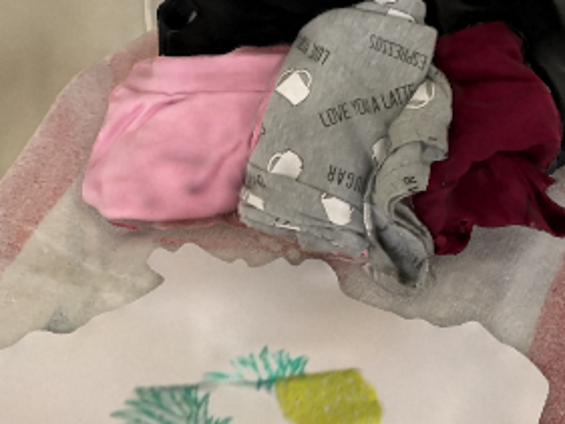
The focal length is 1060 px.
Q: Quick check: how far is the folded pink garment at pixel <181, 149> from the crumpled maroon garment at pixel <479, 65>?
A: A straight line from the folded pink garment at pixel <181, 149> to the crumpled maroon garment at pixel <479, 65> would be 10.5 inches long.
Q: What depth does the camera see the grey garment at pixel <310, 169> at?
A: The estimated depth of the grey garment at pixel <310, 169> from the camera is 35.4 inches.
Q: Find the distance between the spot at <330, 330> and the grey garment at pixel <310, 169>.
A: The segment joining the spot at <330, 330> and the grey garment at pixel <310, 169> has a length of 5.4 inches.
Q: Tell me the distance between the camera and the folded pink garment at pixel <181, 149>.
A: The picture puts the folded pink garment at pixel <181, 149> at a depth of 37.8 inches.
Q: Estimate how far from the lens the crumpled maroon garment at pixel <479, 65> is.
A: From the viewpoint of this photo, the crumpled maroon garment at pixel <479, 65> is 36.7 inches away.
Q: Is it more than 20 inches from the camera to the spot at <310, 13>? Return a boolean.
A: True
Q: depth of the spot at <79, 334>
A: The range from the camera to the spot at <79, 334> is 35.3 inches.
